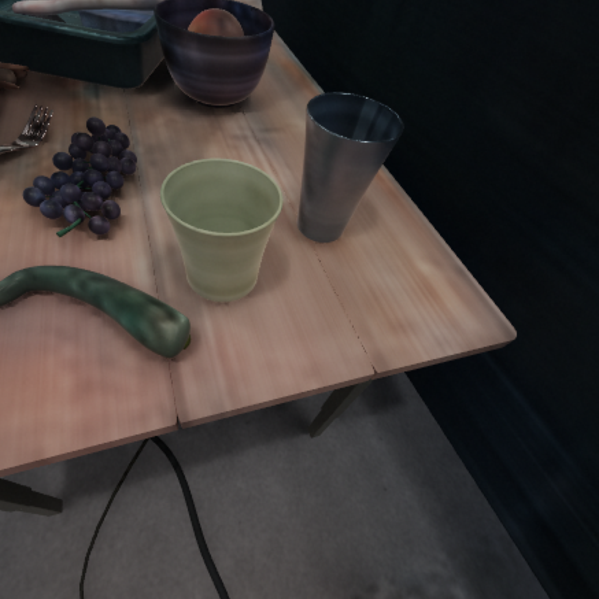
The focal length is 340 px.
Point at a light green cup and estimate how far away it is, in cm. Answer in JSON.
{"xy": [230, 195], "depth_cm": 26.1}
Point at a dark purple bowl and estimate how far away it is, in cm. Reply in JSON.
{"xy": [222, 60], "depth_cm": 38.0}
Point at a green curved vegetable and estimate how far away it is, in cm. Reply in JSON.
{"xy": [165, 324], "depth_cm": 21.9}
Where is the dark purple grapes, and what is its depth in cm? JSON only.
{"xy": [52, 209], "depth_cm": 28.2}
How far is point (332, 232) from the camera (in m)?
0.313
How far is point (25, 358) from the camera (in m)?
0.230
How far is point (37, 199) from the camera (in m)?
0.285
